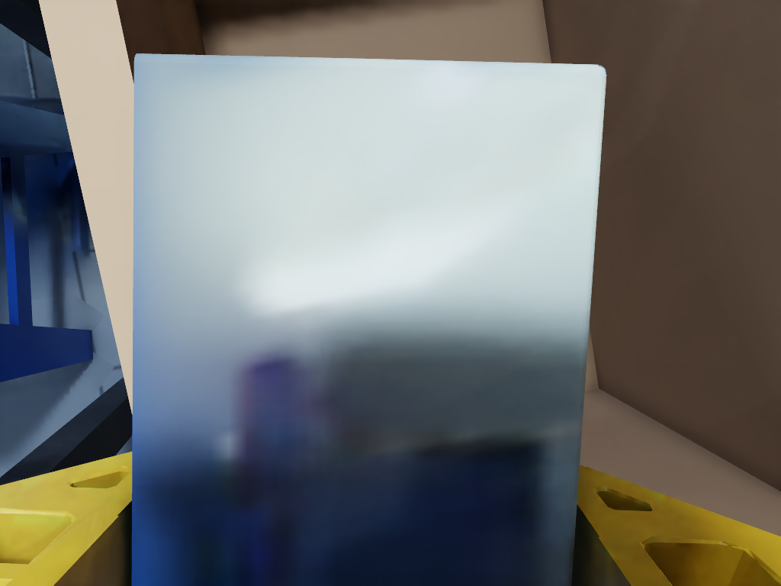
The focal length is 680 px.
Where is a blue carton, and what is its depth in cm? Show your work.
Location: (384, 219)
Edge pixels: (132, 319), (588, 326)
Size in the image = sqrt((588 - 132)^2 + (326 - 319)^2) = 456 px
True size ≈ 4.7 cm
Distance = focal length * true size / size in the image = 680 * 4.7 / 456 = 7.0 cm
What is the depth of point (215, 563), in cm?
7.4
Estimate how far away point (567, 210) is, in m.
0.068
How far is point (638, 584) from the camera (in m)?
0.063
